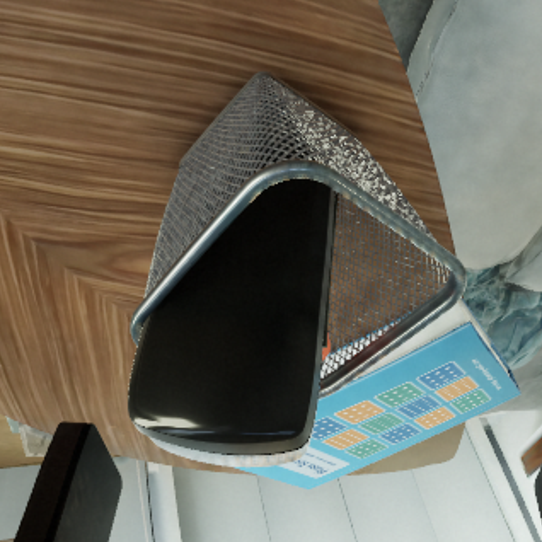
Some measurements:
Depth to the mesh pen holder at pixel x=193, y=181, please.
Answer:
8.5 inches.
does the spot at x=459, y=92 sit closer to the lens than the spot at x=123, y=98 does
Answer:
No.
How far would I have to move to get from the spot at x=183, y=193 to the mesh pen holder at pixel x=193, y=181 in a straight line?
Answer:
0.3 inches.
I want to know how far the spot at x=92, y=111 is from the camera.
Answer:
9.5 inches.
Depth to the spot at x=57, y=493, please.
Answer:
3.2 inches.
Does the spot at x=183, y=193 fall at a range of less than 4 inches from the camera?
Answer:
No.
